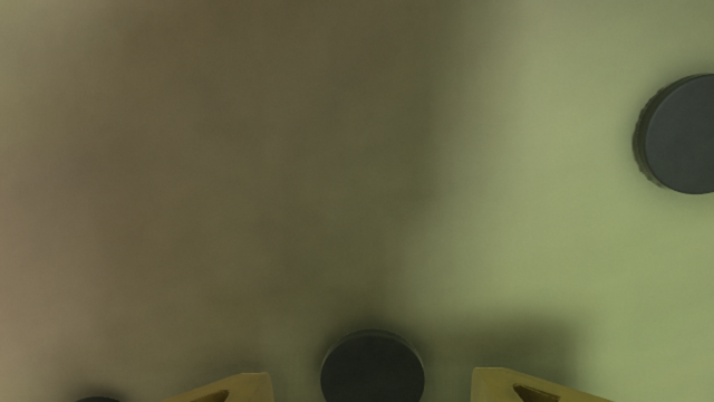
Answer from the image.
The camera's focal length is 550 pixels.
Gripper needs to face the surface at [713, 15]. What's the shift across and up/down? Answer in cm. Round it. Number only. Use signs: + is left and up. [-5, 6]
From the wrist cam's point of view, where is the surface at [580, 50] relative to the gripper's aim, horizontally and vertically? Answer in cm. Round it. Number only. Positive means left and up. [-3, 5]
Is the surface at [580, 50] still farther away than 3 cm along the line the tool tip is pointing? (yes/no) No.
